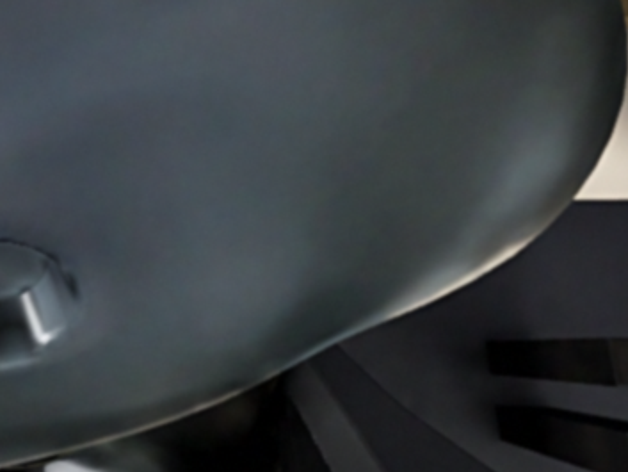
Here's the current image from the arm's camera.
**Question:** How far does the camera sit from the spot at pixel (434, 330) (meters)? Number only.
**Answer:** 1.174

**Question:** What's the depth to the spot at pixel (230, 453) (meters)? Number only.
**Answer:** 0.099

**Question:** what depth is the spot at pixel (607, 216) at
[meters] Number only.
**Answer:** 1.245

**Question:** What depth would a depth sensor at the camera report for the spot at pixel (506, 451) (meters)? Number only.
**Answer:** 1.158

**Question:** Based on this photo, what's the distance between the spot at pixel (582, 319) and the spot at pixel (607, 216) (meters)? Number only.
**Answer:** 0.180

